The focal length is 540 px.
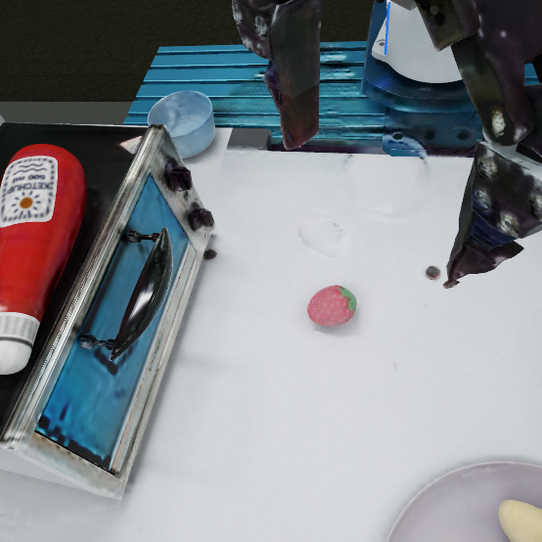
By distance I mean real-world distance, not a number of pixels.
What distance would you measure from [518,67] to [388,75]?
0.711m

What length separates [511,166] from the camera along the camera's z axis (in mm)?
137

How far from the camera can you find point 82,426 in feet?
1.652

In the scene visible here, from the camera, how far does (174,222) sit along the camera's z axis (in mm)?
652

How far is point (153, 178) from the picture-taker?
594mm

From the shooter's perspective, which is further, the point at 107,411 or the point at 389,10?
the point at 389,10

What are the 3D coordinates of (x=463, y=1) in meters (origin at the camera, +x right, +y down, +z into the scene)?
(0.042, -0.058, 0.115)

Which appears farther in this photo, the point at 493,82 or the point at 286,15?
the point at 286,15

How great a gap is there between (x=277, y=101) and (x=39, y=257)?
32.5 cm

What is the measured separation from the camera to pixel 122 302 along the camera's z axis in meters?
0.554

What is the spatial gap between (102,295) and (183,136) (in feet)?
1.289

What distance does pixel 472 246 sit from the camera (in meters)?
0.175

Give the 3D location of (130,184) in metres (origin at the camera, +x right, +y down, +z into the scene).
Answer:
(-0.152, -0.094, 0.570)

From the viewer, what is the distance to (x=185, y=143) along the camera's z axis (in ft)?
2.769

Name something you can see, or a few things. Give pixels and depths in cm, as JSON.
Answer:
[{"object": "pink strawberry", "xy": [339, 302], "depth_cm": 64.4}, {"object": "red ketchup bottle", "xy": [36, 252], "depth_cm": 46.9}]

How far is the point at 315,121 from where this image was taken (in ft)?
0.783

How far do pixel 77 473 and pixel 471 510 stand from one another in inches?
15.04

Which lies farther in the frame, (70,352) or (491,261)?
(70,352)
